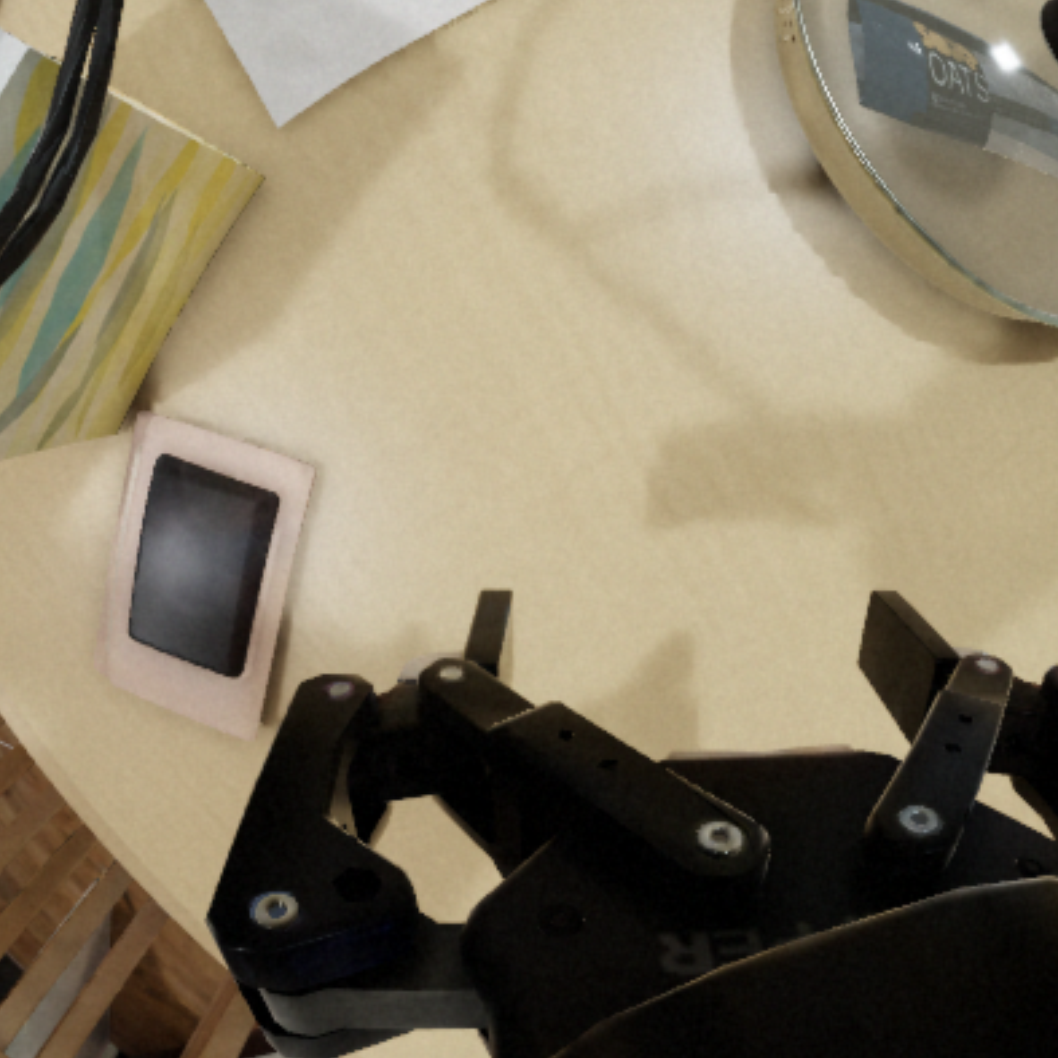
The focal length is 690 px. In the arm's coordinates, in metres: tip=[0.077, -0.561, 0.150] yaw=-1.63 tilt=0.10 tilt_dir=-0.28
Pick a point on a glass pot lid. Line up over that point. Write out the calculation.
Glass pot lid: at (925, 41)
Going straight down, the gripper lands at: (651, 543)
Offset right in the picture ≈ 0.079 m
Offset up in the picture ≈ 0.172 m
Picture right, in the arm's axes = (cos(yaw), sin(yaw)) = (cos(-1.63), sin(-1.63)) = (-0.059, -0.998)
Picture up, in the arm's axes = (-sin(yaw), cos(yaw)) = (0.998, -0.059)
Move = offset right * picture right + offset up * picture up = 0.079 * (-0.059, -0.998) + 0.172 * (0.998, -0.059) = (0.167, -0.089) m
Goal = tip + move = (0.077, -0.561) + (0.167, -0.089) = (0.244, -0.650) m
Length of the move = sqrt(0.167^2 + (-0.089)^2) = 0.189 m
Lined up to begin with (within 0.02 m)? 0.189 >= 0.02, so no
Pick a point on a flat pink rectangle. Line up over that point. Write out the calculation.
Flat pink rectangle: at (213, 524)
Going straight down, the gripper lands at: (651, 543)
Offset right in the picture ≈ -0.152 m
Offset up in the picture ≈ 0.010 m
Picture right, in the arm's axes = (cos(yaw), sin(yaw)) = (cos(-1.63), sin(-1.63)) = (-0.059, -0.998)
Picture up, in the arm's axes = (-sin(yaw), cos(yaw)) = (0.998, -0.059)
Move = offset right * picture right + offset up * picture up = -0.152 * (-0.059, -0.998) + 0.010 * (0.998, -0.059) = (0.019, 0.151) m
Goal = tip + move = (0.077, -0.561) + (0.019, 0.151) = (0.096, -0.410) m
Length of the move = sqrt(0.019^2 + 0.151^2) = 0.152 m
Lined up to begin with (within 0.02 m)? 0.152 >= 0.02, so no
